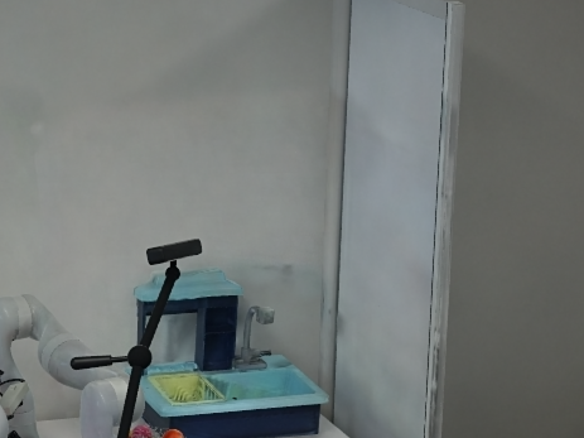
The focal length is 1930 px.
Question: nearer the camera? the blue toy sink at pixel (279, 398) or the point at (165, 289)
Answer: point at (165, 289)

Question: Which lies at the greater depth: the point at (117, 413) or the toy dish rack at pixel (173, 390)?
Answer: toy dish rack at pixel (173, 390)

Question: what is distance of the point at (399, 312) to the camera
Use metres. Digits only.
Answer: 4.33

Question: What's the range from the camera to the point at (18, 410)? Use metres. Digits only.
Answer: 4.00

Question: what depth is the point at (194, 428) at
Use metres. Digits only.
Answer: 4.31

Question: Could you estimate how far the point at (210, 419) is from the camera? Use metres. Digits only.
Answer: 4.32

